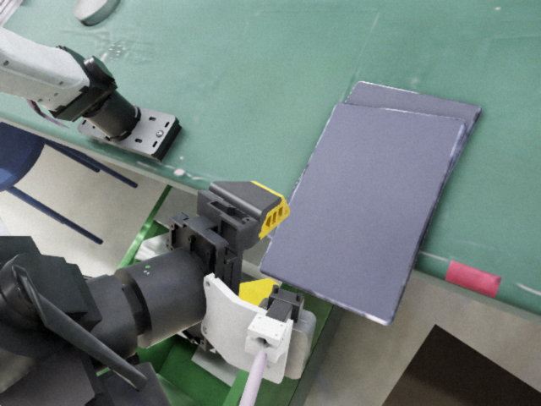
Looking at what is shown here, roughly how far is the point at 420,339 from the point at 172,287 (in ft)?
3.017

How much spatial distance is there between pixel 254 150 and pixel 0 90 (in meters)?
0.289

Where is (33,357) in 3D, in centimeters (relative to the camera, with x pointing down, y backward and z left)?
(6.4, -16.8, 9.8)

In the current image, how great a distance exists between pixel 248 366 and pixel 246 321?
0.037 metres

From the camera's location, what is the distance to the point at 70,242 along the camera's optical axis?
166.8cm

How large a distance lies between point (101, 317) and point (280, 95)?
435 mm

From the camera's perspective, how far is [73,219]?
67.70 inches

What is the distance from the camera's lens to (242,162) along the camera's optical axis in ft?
1.806

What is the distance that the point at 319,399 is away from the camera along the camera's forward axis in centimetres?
105.4

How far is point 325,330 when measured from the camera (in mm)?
1038

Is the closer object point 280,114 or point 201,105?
point 280,114

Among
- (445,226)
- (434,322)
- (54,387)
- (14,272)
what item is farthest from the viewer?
(434,322)

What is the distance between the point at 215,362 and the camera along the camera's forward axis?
1.031 meters

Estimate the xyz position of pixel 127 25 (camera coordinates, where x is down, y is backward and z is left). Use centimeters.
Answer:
(-35.6, -82.1, 28.8)

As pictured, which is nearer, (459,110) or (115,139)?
(459,110)

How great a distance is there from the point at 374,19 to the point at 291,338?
47.8 centimetres

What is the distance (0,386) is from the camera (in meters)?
0.173

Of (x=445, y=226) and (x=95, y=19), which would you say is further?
(x=95, y=19)

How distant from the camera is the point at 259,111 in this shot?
22.81 inches

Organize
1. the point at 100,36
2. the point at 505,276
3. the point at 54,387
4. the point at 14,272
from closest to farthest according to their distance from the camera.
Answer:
the point at 14,272, the point at 54,387, the point at 505,276, the point at 100,36

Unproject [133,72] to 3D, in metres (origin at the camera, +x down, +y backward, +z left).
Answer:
(-0.238, -0.742, 0.250)

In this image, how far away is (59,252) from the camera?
5.468 feet

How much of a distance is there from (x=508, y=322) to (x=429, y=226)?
72.9 centimetres
